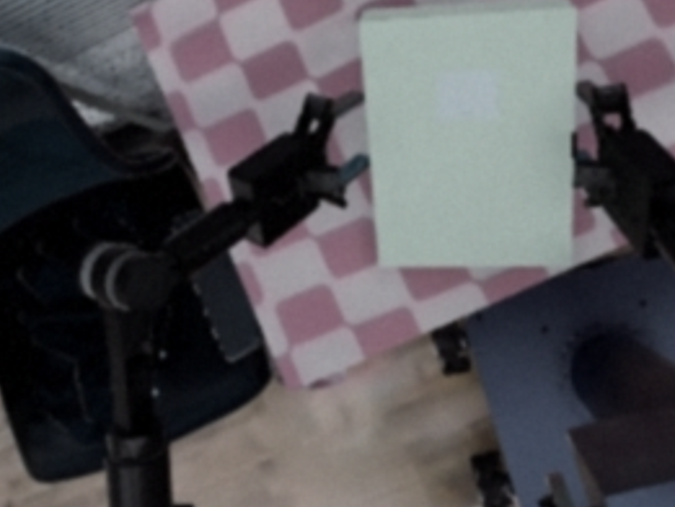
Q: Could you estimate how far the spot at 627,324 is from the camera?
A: About 1501 mm.
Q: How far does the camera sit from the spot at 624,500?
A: About 709 mm.
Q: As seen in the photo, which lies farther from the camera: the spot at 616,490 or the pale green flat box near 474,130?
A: The pale green flat box near 474,130.
